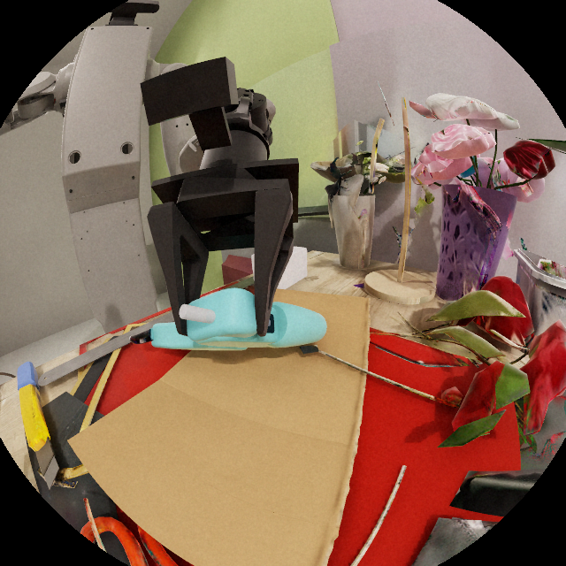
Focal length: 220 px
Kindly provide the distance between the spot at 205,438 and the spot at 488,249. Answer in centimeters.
approximately 36.2 cm
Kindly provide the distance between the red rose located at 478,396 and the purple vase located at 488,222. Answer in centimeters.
approximately 22.3 cm
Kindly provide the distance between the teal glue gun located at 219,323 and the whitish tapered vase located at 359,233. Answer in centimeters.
approximately 35.8 cm
